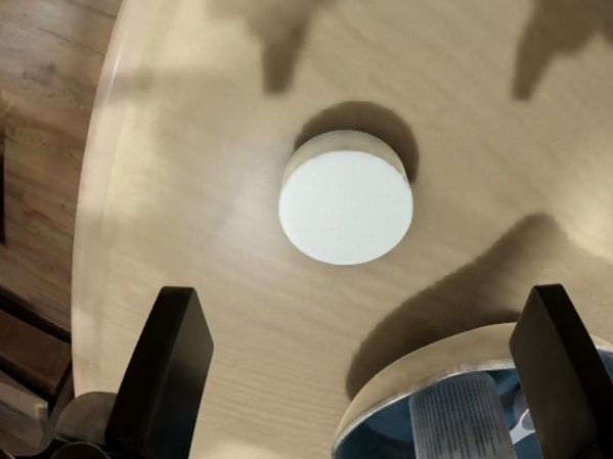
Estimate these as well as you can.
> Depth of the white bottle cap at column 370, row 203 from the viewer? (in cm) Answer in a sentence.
The camera is separated from the white bottle cap at column 370, row 203 by 12.1 cm.
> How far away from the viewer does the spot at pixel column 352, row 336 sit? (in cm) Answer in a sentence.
The spot at pixel column 352, row 336 has a depth from the camera of 18.4 cm.
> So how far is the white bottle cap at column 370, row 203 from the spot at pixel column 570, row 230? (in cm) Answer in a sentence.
The vector from the white bottle cap at column 370, row 203 to the spot at pixel column 570, row 230 has a length of 9.6 cm.
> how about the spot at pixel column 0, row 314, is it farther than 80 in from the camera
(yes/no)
No
